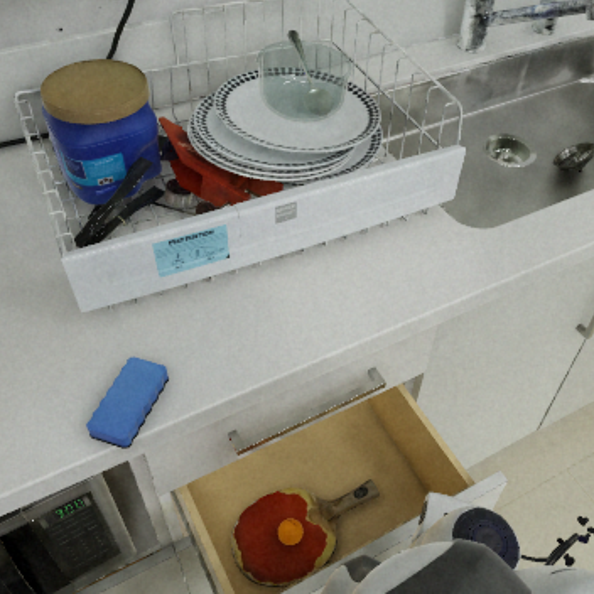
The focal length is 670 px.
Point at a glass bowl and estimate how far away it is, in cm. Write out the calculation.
Position in the image: (321, 97)
Endpoints: (258, 81), (348, 81)
Span in the image = 348 - 258 = 90 px
Physical span: about 13.8 cm
Depth = focal length * physical span / span in the image = 670 * 13.8 / 90 = 102.7 cm
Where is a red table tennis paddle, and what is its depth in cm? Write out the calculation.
Position in the image: (269, 559)
Endpoints: (234, 561), (377, 489)
Span in the image = sqrt((377 - 234)^2 + (561 - 489)^2) = 160 px
Physical span: about 25.6 cm
Depth = focal length * physical span / span in the image = 670 * 25.6 / 160 = 107.2 cm
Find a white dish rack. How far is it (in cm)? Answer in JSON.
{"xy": [113, 279], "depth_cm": 83.6}
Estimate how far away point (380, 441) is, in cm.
121.7
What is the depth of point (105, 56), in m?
1.099
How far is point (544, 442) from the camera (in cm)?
178.1
